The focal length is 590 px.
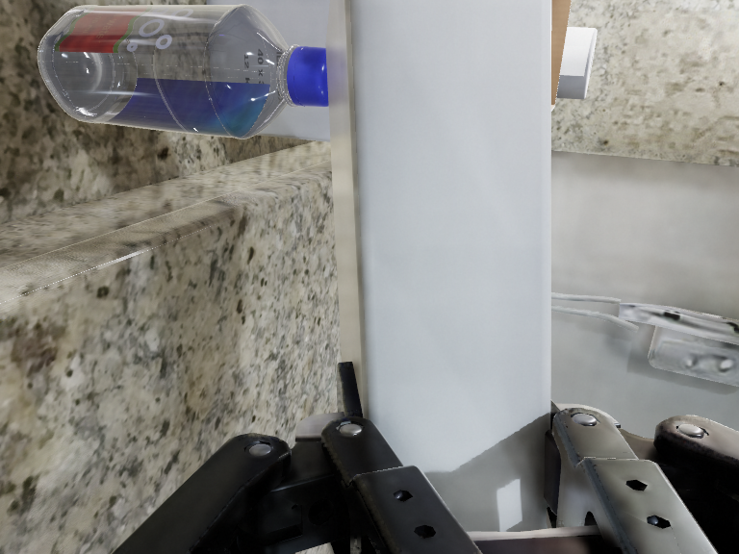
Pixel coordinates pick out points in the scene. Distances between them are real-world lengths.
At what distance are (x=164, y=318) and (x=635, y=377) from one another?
105.1 centimetres

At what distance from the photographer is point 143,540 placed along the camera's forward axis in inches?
3.36

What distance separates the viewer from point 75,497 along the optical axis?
267 mm

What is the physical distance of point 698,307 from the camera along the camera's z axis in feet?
3.524

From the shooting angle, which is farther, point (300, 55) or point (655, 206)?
point (655, 206)

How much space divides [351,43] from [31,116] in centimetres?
30.3

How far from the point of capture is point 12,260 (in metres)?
0.276

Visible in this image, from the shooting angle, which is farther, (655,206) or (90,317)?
(655,206)

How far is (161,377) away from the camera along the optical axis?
314mm

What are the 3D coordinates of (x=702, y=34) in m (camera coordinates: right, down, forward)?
(0.506, -0.371, 0.937)

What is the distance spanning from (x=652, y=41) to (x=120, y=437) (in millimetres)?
990

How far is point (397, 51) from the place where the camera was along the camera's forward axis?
0.116 m

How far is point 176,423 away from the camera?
33.6cm

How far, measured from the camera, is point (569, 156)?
3.513ft

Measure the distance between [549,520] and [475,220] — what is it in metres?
0.066

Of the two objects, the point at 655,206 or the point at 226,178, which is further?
the point at 655,206

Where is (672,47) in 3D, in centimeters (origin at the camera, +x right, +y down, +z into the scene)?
(47.0, -35.8, 95.5)
